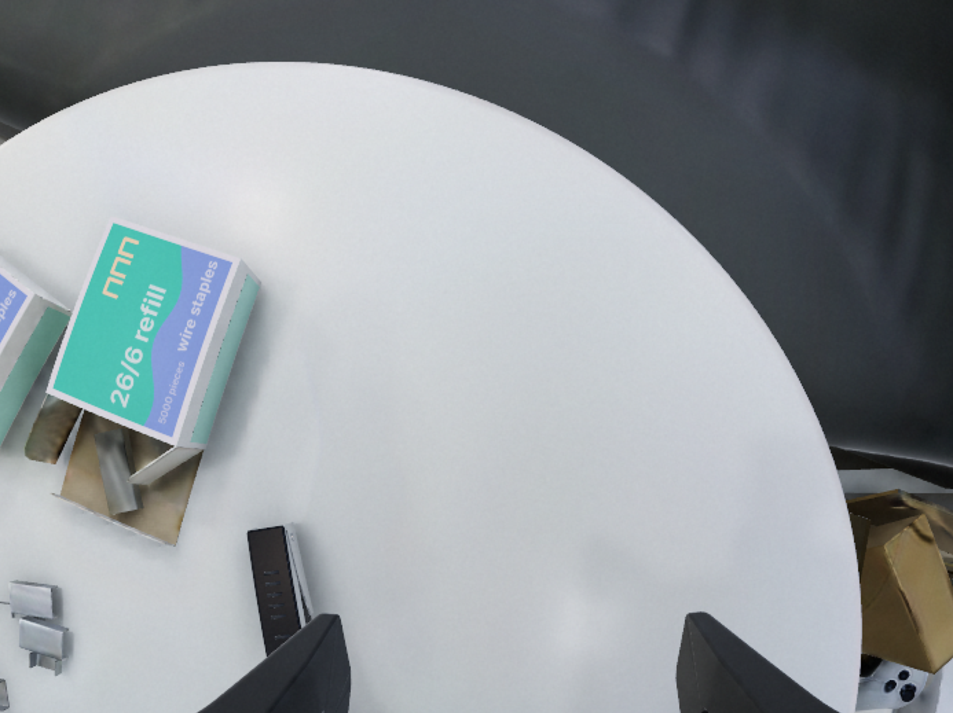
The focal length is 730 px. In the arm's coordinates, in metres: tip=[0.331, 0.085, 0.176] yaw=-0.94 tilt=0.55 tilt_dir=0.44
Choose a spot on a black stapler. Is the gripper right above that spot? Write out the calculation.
Black stapler: at (283, 581)
Spot straight below the gripper: (460, 539)
Error right in the picture ≈ -0.060 m
Error up in the picture ≈ -0.013 m
Picture right, in the arm's axes = (cos(yaw), sin(yaw)) = (cos(-0.94), sin(-0.94)) = (0.590, -0.808)
Picture up, in the arm's axes = (-sin(yaw), cos(yaw)) = (0.808, 0.590)
Move = error right · picture right + error up · picture up = -0.060 · (0.590, -0.808) + (-0.013) · (0.808, 0.590) = (-0.046, 0.041) m
Goal = tip + move = (0.331, 0.085) + (-0.046, 0.041) = (0.285, 0.126) m
Length of the move = √((-0.046)² + 0.041²) = 0.062 m
Lined up (within 0.02 m)? 0.062 ≥ 0.02, so no
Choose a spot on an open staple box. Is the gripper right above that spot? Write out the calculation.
Open staple box: at (169, 338)
Spot straight below the gripper: (460, 539)
Error right in the picture ≈ -0.098 m
Error up in the picture ≈ 0.066 m
Picture right, in the arm's axes = (cos(yaw), sin(yaw)) = (cos(-0.94), sin(-0.94)) = (0.590, -0.808)
Picture up, in the arm's axes = (-sin(yaw), cos(yaw)) = (0.808, 0.590)
Move = error right · picture right + error up · picture up = -0.098 · (0.590, -0.808) + 0.066 · (0.808, 0.590) = (-0.004, 0.118) m
Goal = tip + move = (0.331, 0.085) + (-0.004, 0.118) = (0.327, 0.203) m
Length of the move = √((-0.004)² + 0.118²) = 0.118 m
Lined up (within 0.02 m)? 0.118 ≥ 0.02, so no
